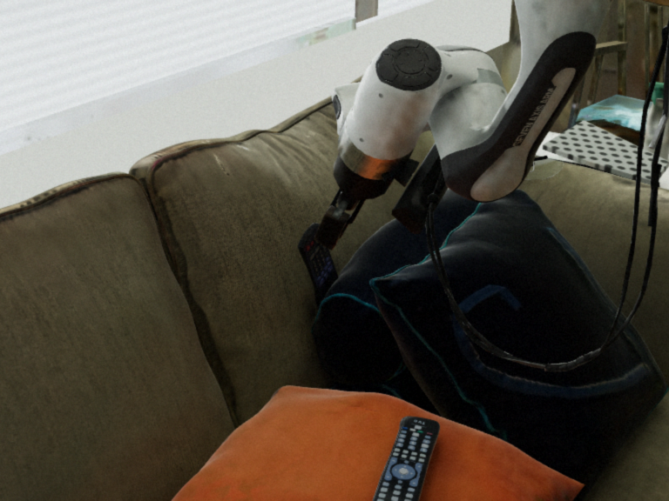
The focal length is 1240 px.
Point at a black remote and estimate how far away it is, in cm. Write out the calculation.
Pixel: (410, 467)
Endpoints: (389, 456), (427, 467)
Size in the image = √((427 − 389)² + (467 − 456)²) = 40 px
Actual size ≈ 4.4 cm
Depth = focal length × actual size ÷ size in the image = 1240 × 4.4 ÷ 40 = 136.4 cm
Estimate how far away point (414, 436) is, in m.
1.42
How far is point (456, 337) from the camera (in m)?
1.63
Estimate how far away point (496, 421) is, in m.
1.65
